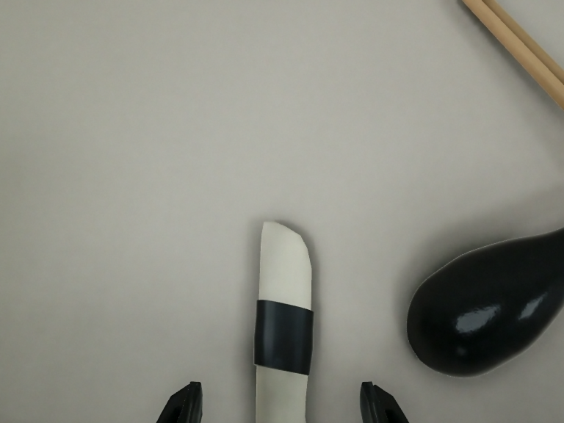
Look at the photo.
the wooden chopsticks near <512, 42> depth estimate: 16.8 cm.
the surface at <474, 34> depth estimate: 18.6 cm.
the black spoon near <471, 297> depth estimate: 13.6 cm.
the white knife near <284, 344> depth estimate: 14.0 cm.
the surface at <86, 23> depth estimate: 18.8 cm.
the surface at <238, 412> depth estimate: 14.8 cm.
